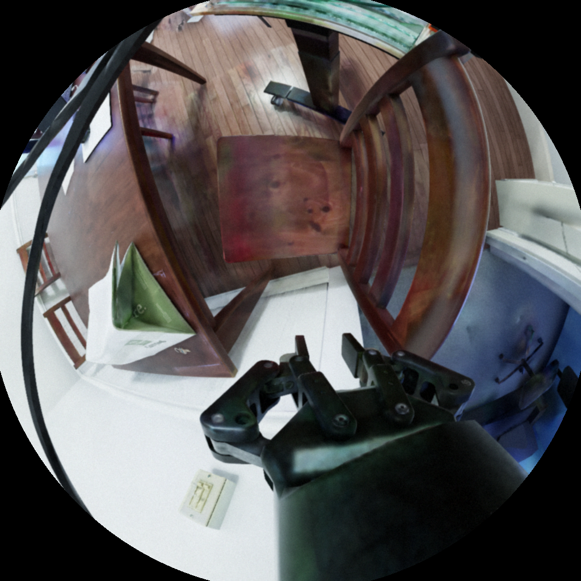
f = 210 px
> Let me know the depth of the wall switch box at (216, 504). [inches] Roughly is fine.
Estimated at 8 inches.
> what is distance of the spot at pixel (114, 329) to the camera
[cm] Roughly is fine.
Looks like 33 centimeters.
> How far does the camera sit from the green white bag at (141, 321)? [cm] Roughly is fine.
Roughly 47 centimeters from the viewpoint.
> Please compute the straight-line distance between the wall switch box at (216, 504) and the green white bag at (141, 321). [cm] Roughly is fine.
Looks like 48 centimeters.
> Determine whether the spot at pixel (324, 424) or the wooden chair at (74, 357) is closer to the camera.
I'd say the spot at pixel (324, 424).
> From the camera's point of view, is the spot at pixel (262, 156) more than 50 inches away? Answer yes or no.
no
